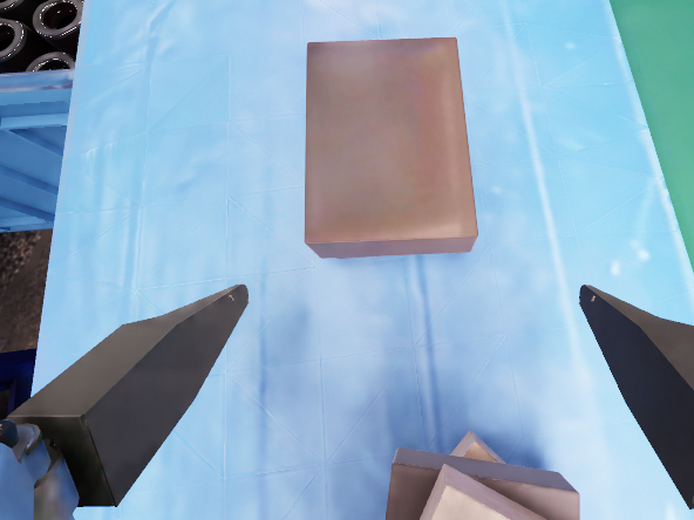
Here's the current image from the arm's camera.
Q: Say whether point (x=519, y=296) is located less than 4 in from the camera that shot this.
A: No.
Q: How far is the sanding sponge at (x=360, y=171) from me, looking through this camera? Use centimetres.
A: 17.9 cm.
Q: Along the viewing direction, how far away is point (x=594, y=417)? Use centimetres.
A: 18.4 cm.
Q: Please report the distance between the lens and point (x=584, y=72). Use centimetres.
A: 21.9 cm.
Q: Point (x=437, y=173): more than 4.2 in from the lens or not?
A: Yes.
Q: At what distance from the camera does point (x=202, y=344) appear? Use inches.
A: 4.3 in.
